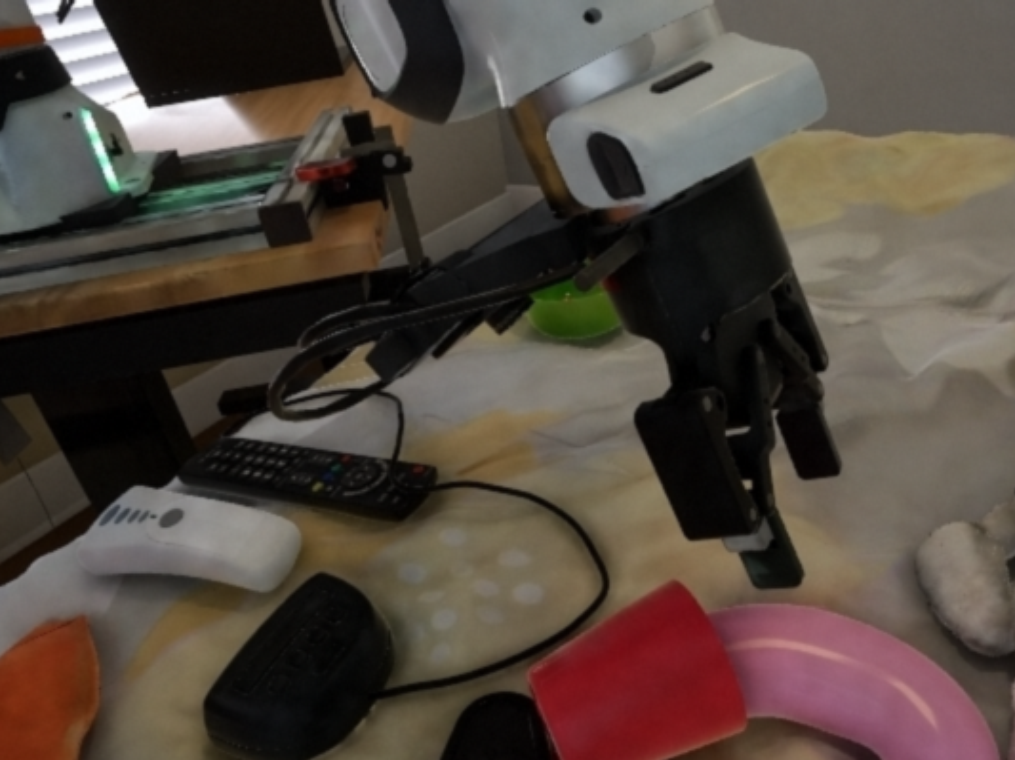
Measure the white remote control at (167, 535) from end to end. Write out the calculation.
Actual size ≈ 13.8 cm
Endpoints: (91, 527), (300, 549)
Size in the image = sqrt((300 - 91)^2 + (549 - 527)^2) = 210 px
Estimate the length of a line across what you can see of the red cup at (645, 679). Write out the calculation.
Actual size ≈ 8.5 cm
Endpoints: (543, 720), (723, 648)
Size in the image = sqrt((723 - 543)^2 + (720 - 648)^2) = 194 px
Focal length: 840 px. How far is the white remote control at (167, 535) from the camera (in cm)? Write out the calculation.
Depth = focal length * actual size / size in the image = 840 * 13.8 / 210 = 55.2 cm
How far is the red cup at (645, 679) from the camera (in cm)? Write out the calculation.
Depth = focal length * actual size / size in the image = 840 * 8.5 / 194 = 36.8 cm
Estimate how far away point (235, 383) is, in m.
2.08
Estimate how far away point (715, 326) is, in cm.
32.4
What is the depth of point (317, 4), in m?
1.43
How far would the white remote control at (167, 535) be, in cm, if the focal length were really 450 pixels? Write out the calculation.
Depth = focal length * actual size / size in the image = 450 * 13.8 / 210 = 29.6 cm
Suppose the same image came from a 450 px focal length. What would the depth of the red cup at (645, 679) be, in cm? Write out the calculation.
Depth = focal length * actual size / size in the image = 450 * 8.5 / 194 = 19.7 cm
